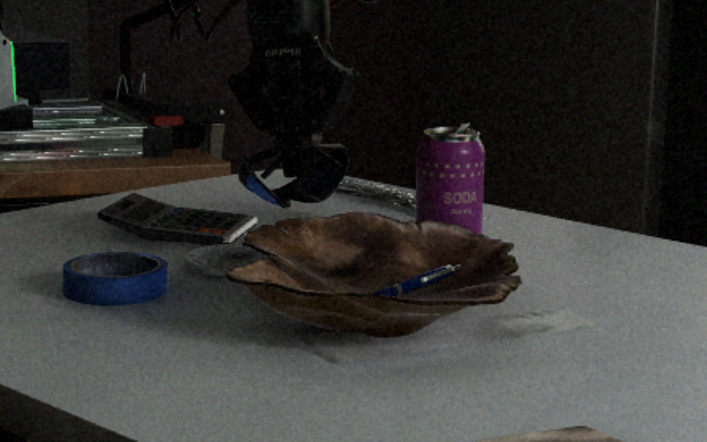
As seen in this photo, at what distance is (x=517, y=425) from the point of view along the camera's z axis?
1.02 metres

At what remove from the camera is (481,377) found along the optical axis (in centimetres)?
112.2

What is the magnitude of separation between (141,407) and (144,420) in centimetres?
2.5

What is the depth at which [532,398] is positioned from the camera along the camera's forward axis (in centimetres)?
107.9

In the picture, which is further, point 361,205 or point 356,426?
point 361,205

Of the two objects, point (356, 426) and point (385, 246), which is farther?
point (385, 246)

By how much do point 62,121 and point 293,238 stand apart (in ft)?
2.28

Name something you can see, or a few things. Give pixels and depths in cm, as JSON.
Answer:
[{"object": "blue tape roll", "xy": [132, 279], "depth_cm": 128.5}, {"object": "silver calculator", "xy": [152, 224], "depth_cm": 151.4}, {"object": "pen", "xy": [431, 278], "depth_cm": 130.9}, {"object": "brown wooden dish", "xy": [332, 254], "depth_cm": 134.9}]

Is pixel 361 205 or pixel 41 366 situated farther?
pixel 361 205

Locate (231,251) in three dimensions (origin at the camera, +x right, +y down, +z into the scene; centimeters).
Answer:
(-11.8, 2.9, 145.0)

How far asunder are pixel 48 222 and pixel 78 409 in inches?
22.95

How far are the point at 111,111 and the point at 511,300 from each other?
0.86m

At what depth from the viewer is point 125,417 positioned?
1026 millimetres

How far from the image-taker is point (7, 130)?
1.82 metres

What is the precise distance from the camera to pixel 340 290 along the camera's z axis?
128.4cm

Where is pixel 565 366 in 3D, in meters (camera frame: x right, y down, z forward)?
(0.162, 0.111, 1.151)

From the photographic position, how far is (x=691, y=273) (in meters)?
1.43

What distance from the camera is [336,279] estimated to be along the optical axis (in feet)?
4.30
